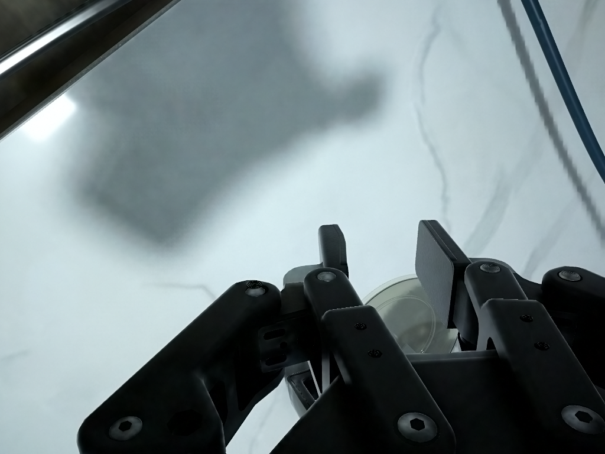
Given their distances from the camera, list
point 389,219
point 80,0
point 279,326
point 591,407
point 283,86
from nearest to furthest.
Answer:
point 591,407 < point 279,326 < point 283,86 < point 389,219 < point 80,0

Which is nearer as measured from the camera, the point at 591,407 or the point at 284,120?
the point at 591,407

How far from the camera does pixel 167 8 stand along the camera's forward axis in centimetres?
25.2

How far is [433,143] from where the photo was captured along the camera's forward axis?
352 millimetres

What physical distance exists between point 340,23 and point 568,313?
0.760 feet

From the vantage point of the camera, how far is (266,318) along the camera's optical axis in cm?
11.3

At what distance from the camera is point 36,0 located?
3.164ft

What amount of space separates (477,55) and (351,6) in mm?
109

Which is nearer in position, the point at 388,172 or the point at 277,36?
the point at 277,36

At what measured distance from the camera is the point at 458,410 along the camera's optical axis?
8.2cm

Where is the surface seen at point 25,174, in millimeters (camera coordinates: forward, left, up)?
(253, 149, 28)

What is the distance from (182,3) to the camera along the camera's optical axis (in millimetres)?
253

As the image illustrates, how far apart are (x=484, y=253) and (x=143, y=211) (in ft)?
0.954

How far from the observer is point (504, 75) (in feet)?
1.166

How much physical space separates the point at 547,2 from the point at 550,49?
0.070 metres

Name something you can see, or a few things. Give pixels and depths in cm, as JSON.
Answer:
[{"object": "dark blue cable", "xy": [528, 5], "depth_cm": 29.2}]

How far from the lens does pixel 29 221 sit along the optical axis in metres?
0.262

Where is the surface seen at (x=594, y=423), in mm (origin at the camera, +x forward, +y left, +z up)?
(70, -43, -29)
